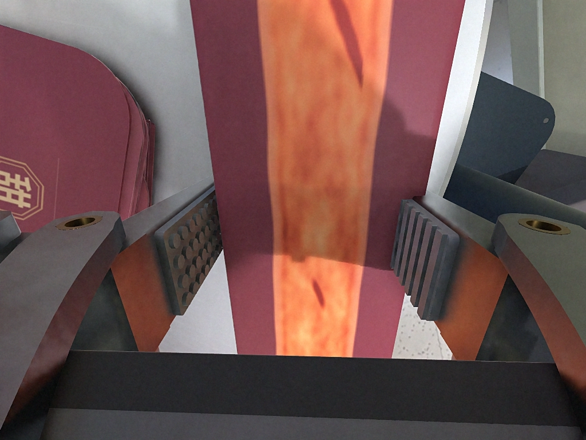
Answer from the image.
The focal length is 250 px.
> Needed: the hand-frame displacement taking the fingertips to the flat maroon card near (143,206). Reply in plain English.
9.3 cm left, 1.7 cm down and 3.5 cm forward in the gripper frame.
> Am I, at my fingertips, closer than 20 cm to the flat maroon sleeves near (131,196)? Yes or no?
yes
